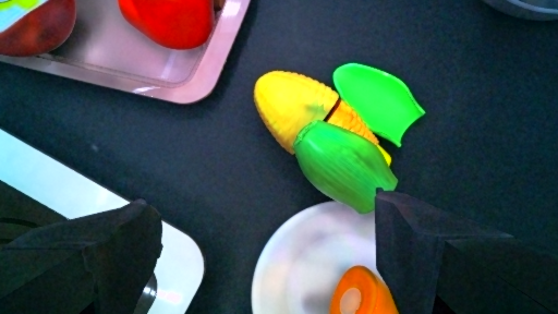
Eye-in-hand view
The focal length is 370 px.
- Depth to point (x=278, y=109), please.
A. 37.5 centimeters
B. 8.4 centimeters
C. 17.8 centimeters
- C
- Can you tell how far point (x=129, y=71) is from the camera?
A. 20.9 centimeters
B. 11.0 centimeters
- A
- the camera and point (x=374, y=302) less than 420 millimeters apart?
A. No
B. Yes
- B
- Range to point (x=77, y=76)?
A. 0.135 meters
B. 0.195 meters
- B
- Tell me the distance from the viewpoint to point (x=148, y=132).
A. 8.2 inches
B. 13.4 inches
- A
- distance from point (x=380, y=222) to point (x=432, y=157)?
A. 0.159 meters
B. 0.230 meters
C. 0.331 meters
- A
